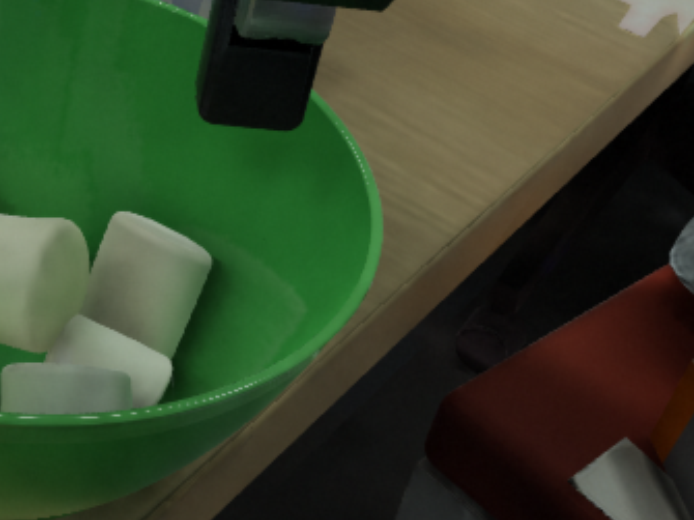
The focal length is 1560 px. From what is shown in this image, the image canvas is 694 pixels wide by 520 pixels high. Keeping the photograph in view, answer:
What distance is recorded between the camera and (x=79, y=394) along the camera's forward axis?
309 mm

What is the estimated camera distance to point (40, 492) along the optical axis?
0.298 m

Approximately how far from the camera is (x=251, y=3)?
0.286 meters

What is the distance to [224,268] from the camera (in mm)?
383

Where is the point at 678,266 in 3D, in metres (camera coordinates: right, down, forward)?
(0.161, 0.003, 0.774)

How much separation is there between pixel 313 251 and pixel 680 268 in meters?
0.448

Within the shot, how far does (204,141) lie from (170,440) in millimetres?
117

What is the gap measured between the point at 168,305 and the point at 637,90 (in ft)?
0.829

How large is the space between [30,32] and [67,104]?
0.067ft

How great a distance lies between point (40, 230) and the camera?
0.328 meters

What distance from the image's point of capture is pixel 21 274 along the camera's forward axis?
1.056ft

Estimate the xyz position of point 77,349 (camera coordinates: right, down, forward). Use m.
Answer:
(-0.059, 0.019, 0.339)

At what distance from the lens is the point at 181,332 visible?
1.229 ft

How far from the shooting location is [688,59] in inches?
24.19
